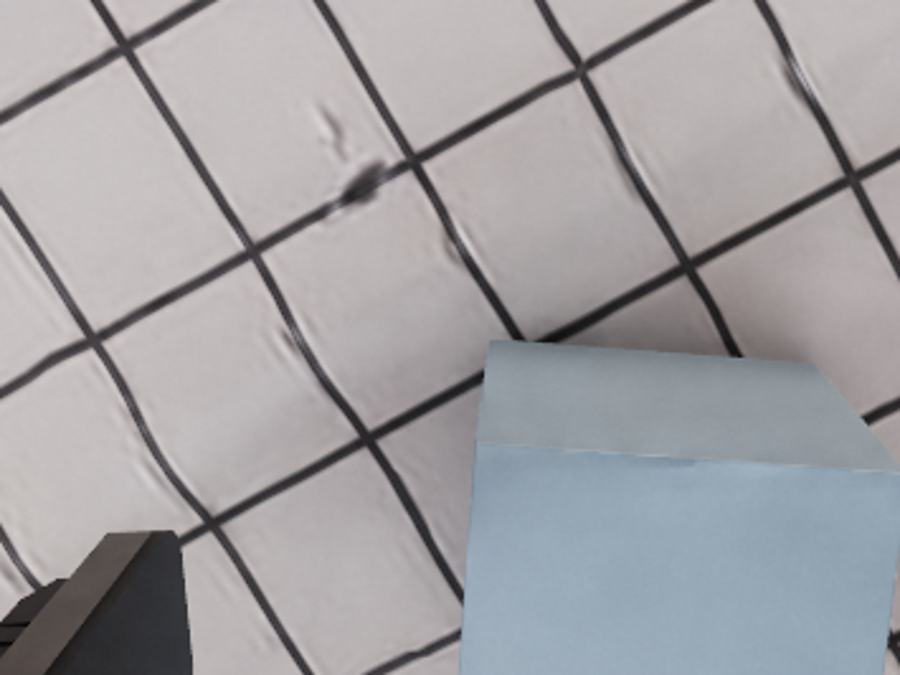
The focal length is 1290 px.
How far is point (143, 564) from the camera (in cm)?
13.2
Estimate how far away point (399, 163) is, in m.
0.264
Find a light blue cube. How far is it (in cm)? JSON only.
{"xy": [718, 648], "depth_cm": 21.0}
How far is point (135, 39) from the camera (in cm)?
25.9
